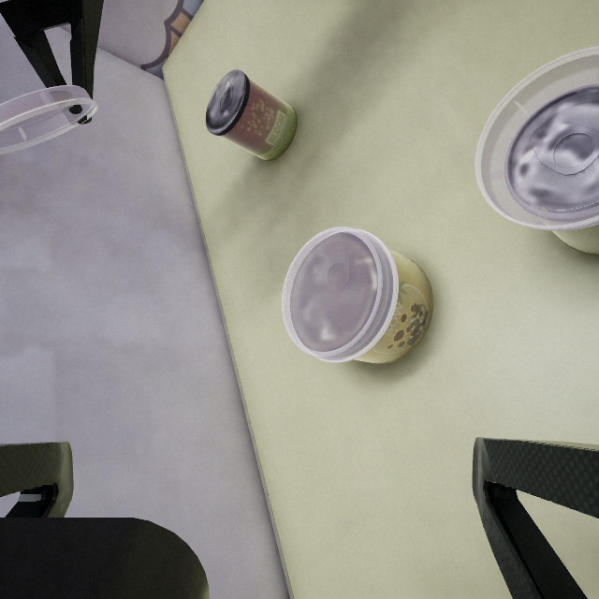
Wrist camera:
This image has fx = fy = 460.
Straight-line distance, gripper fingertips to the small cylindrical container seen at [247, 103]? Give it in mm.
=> 342 millimeters
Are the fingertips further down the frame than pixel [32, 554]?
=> no
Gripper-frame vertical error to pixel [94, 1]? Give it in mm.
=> 203 millimeters up
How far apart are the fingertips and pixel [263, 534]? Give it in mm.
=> 266 millimeters
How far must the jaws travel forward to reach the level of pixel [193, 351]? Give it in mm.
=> 285 millimeters
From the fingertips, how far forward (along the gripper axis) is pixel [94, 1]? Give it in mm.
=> 188 millimeters
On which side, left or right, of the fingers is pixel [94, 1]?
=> left
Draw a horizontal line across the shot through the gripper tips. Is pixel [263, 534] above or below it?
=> below
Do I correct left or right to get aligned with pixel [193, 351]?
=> left
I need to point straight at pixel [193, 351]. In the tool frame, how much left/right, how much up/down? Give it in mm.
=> 86 millimeters left; 33 millimeters down
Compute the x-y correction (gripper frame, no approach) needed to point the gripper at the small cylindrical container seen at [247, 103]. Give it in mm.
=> 37 millimeters left; 175 millimeters up
